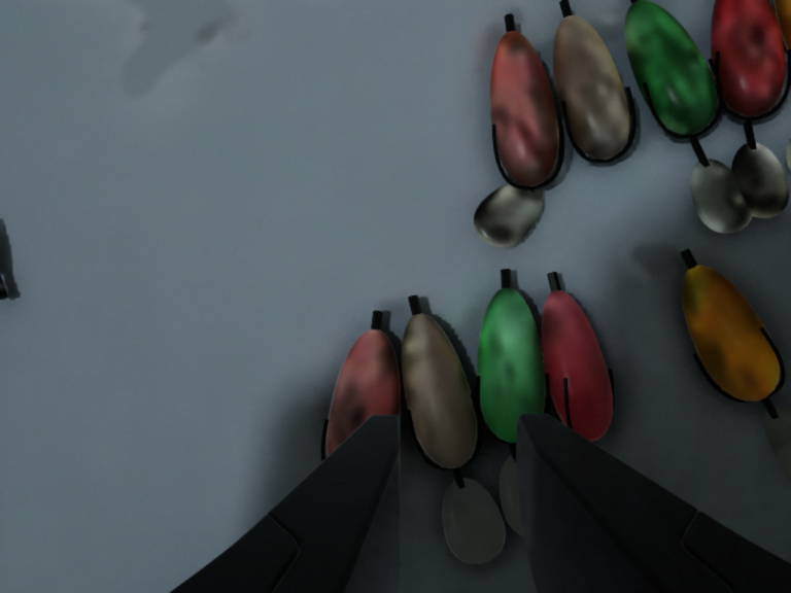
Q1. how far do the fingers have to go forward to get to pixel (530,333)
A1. About 50 mm

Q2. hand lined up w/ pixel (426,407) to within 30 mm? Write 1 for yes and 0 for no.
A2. 1

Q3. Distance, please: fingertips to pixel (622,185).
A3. About 89 mm

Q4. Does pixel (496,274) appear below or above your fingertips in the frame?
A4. Above

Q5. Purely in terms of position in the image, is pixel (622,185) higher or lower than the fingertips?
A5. Higher

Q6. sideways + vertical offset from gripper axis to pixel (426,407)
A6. 3 mm left and 15 mm down

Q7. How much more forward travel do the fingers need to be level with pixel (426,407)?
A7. About 42 mm

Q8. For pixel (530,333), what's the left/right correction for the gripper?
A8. 19 mm right

